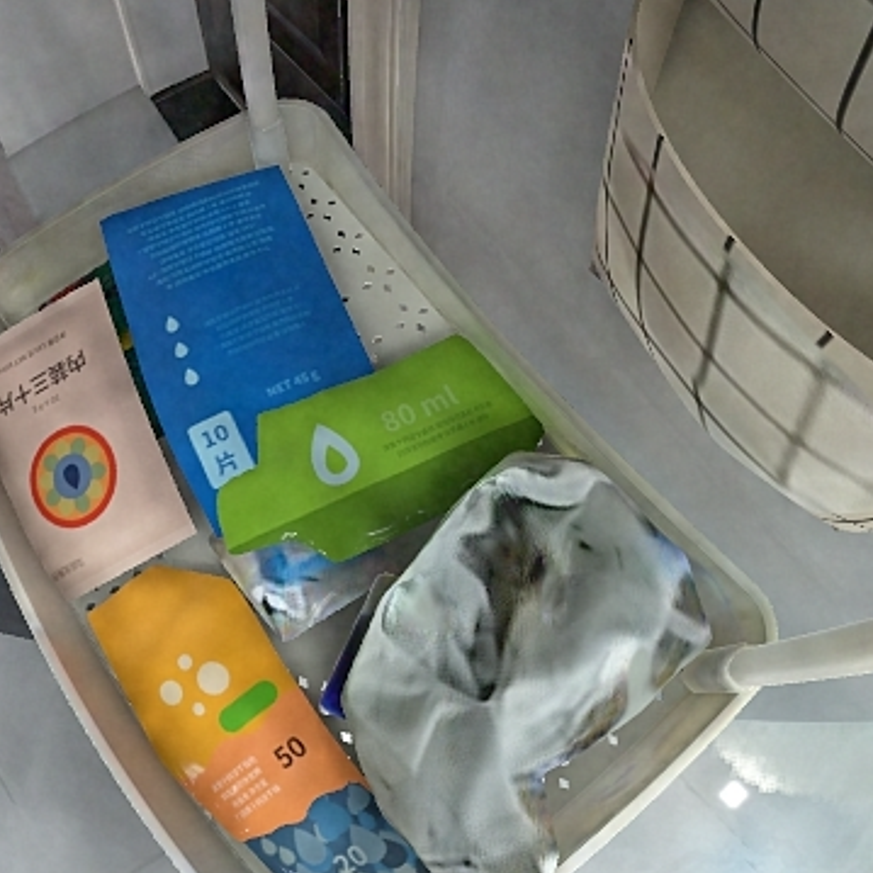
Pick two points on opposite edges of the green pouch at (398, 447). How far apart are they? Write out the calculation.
Actual size ≈ 13.8 cm
Endpoints: (219, 520), (521, 398)
Size in pixels = √((521 − 219)² + (520 − 398)²) = 326 px
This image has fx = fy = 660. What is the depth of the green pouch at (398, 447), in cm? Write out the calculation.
Distance from the camera = focal length × actual size / size in pixels = 660 × 13.8 / 326 = 27.9 cm
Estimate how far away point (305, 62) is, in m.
0.812
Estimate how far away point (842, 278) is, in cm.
20.7
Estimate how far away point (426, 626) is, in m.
0.218
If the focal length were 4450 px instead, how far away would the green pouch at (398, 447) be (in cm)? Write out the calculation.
Distance from the camera = focal length × actual size / size in pixels = 4450 × 13.8 / 326 = 188.4 cm
